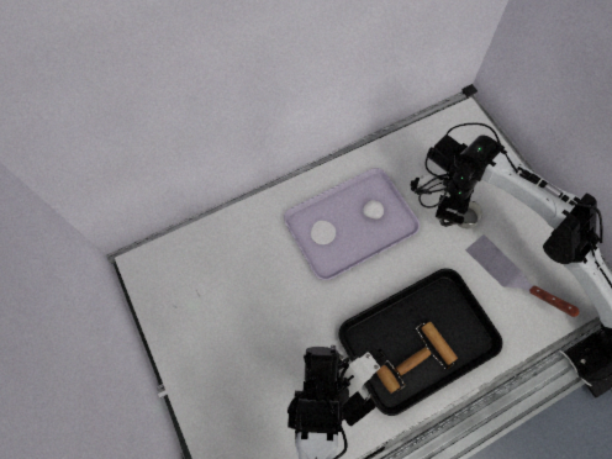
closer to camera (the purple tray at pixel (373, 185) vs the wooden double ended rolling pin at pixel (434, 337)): the wooden double ended rolling pin
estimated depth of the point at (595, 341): 113.3 centimetres
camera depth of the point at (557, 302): 111.8 centimetres
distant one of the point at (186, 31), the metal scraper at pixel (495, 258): the metal scraper at pixel (495, 258)
